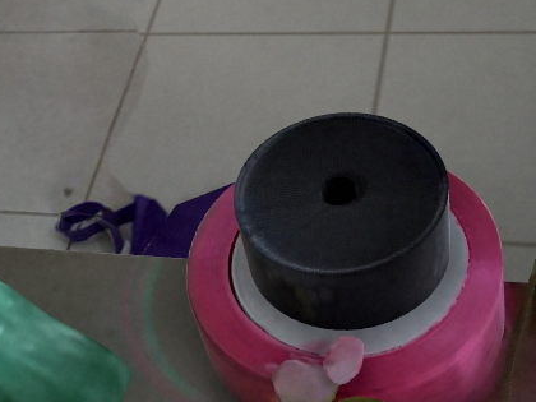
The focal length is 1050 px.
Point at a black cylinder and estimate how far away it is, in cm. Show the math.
Location: (309, 241)
Edge pixels: (338, 112), (345, 330)
Size in the image = sqrt((345 - 338)^2 + (330 - 112)^2) = 218 px
True size: about 5.6 cm
Depth = focal length * true size / size in the image = 1050 * 5.6 / 218 = 27.0 cm
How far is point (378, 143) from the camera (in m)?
0.261
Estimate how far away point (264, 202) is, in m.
0.257
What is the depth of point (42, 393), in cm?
20.3
